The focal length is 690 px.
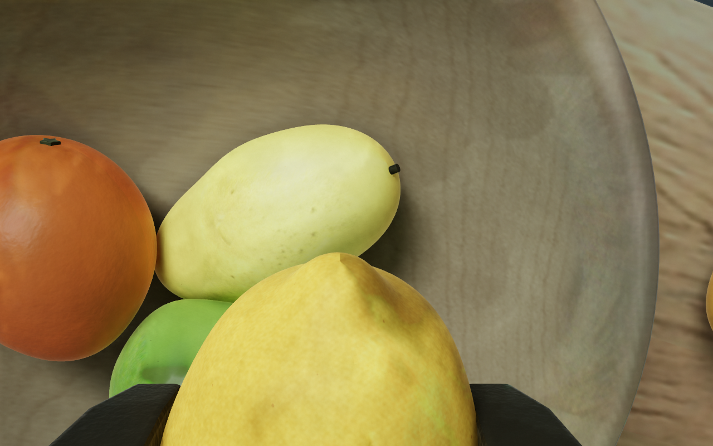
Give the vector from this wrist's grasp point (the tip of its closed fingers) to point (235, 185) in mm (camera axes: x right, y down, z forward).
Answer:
(-34, -54, 84)

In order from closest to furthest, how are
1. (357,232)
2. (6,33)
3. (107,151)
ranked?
(357,232) → (6,33) → (107,151)

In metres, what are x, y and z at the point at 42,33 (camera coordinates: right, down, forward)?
(-0.118, -0.071, 0.261)

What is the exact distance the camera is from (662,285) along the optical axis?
0.328 m

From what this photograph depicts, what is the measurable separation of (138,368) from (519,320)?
136 millimetres

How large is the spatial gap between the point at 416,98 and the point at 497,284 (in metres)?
0.075

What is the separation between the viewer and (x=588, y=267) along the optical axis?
22.1cm

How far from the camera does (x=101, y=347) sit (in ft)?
0.828

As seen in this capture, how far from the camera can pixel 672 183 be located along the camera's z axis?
0.315m

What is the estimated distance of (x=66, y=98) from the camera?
0.279 metres

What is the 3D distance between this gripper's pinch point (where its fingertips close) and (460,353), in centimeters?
13.2

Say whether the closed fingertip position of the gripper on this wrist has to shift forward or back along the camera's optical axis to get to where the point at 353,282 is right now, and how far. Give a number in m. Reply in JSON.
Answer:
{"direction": "back", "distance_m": 0.037}

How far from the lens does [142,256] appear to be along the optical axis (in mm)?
251

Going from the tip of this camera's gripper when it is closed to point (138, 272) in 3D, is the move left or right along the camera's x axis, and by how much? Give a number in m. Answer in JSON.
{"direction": "left", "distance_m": 0.071}

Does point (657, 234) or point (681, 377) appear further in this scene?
point (681, 377)

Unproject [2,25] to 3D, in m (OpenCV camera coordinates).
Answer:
(-0.130, -0.072, 0.254)

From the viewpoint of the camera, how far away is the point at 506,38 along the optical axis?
211 millimetres

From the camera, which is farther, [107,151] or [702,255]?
[702,255]

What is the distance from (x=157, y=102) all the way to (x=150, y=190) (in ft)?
0.127

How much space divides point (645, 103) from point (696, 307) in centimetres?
10.3

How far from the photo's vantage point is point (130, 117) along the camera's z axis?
286 mm

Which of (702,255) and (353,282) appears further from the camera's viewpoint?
(702,255)

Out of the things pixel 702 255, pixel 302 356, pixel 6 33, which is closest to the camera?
pixel 302 356

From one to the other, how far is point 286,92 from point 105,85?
0.073m

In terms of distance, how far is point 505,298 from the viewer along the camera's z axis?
0.843 ft

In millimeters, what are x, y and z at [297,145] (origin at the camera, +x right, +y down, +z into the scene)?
(-20, -27, 239)

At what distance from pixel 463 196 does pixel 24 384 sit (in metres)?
0.202
